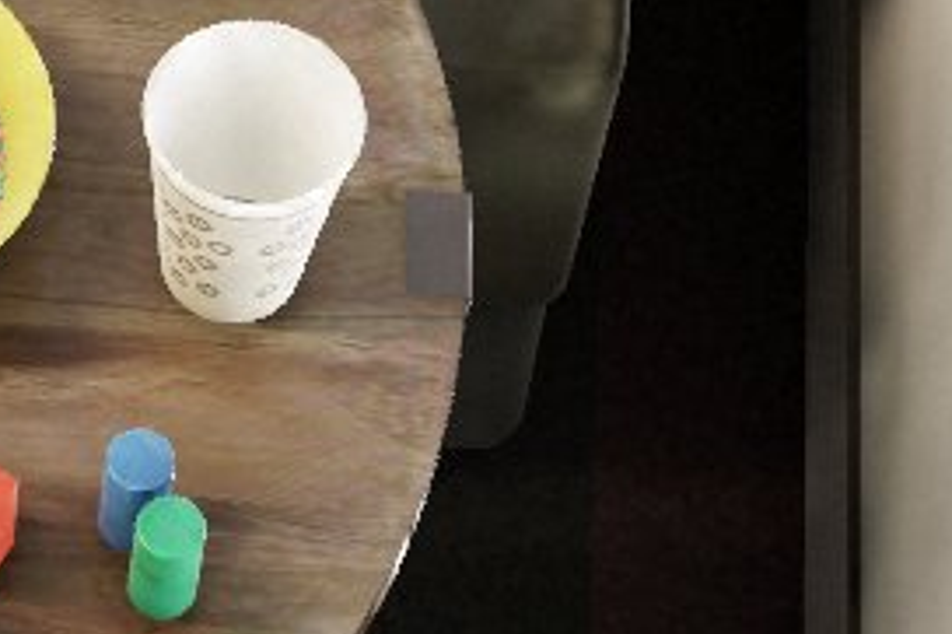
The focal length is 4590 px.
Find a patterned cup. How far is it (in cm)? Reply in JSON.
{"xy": [225, 134], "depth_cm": 192.6}
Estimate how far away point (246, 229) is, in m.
1.848
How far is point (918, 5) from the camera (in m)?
2.863
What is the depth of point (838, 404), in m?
2.991
